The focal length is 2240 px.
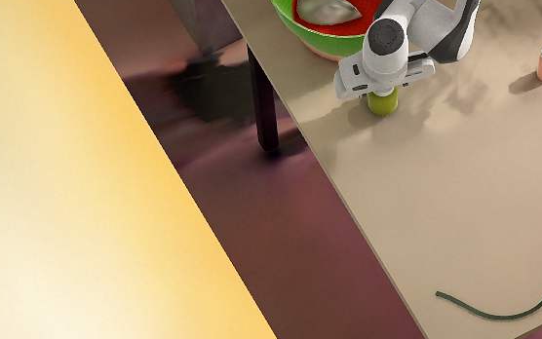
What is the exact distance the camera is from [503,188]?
4.432 meters

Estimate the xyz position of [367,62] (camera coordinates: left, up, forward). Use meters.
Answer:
(-0.185, 0.204, 4.267)

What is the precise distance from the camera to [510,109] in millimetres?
4513

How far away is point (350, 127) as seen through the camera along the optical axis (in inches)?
177.68

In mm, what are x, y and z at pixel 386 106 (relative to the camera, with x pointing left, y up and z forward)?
(-232, 126, 4489)

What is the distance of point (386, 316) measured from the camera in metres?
5.114

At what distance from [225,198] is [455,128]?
0.923 m

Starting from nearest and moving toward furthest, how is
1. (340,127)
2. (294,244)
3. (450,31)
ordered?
(450,31)
(340,127)
(294,244)

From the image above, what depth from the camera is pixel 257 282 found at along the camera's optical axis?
5.169 meters

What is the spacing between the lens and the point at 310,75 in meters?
4.573

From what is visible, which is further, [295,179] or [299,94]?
[295,179]

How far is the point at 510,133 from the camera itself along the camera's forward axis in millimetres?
4487

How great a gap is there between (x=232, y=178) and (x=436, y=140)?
91.6cm

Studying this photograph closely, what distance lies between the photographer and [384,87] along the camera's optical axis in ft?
14.280

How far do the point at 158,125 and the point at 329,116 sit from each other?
0.933 metres

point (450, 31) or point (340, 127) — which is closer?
point (450, 31)

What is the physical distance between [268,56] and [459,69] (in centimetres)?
39.3
